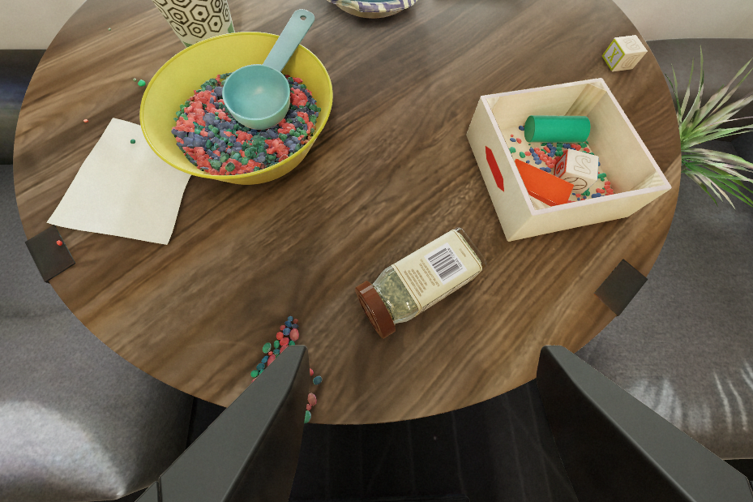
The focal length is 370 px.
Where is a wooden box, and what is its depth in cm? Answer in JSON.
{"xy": [492, 152], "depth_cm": 36.1}
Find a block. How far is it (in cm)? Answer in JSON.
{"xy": [582, 173], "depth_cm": 36.0}
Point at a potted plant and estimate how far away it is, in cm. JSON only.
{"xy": [686, 134], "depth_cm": 101.3}
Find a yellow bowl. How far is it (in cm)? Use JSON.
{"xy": [241, 53], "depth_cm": 39.8}
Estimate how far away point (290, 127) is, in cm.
36.7
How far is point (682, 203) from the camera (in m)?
1.093
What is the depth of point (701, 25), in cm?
123.7
